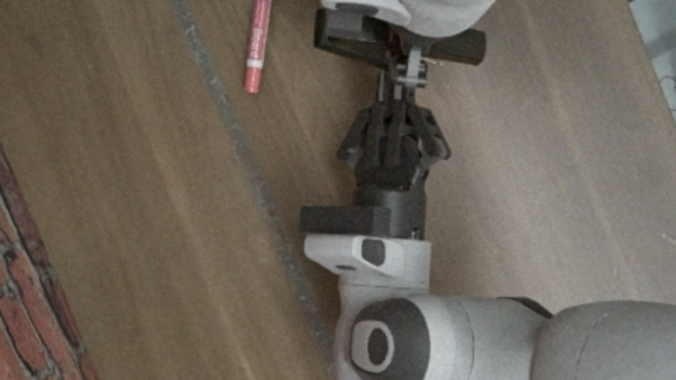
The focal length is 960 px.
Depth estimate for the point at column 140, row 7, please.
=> 1115 millimetres
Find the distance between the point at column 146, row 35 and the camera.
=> 1116 millimetres
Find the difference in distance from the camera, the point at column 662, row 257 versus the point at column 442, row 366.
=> 263 millimetres
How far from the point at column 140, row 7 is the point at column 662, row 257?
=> 660 millimetres
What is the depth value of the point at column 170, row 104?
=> 1118 millimetres
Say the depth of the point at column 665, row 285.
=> 1073 millimetres
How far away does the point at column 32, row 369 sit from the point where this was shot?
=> 995 millimetres
